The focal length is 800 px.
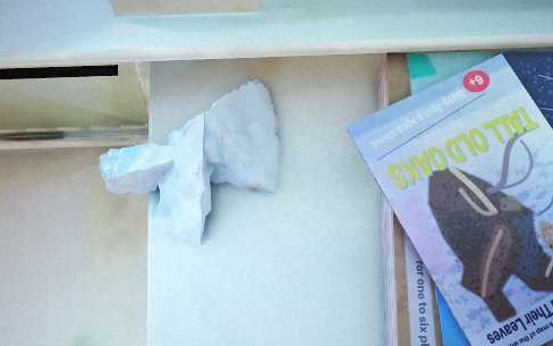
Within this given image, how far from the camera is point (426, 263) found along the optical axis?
629mm

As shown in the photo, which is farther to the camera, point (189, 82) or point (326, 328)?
point (189, 82)

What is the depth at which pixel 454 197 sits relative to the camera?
2.126ft

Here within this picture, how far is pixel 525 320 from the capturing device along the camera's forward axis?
617 mm

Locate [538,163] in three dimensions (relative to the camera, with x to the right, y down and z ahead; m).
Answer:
(0.214, -0.007, 0.661)

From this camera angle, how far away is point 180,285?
2.223 feet

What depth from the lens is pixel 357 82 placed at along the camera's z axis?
748 mm

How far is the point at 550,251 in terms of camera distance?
636 mm

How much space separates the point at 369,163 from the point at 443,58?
120 millimetres

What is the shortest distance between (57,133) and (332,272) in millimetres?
412

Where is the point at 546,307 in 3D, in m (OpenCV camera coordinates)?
(0.207, 0.104, 0.621)

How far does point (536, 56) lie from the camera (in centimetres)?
69.8

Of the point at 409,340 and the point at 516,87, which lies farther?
the point at 516,87

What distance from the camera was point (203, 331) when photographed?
2.183ft

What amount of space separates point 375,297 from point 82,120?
0.41 meters

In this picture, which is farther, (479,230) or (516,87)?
(516,87)

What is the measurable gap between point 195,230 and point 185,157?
0.07 metres
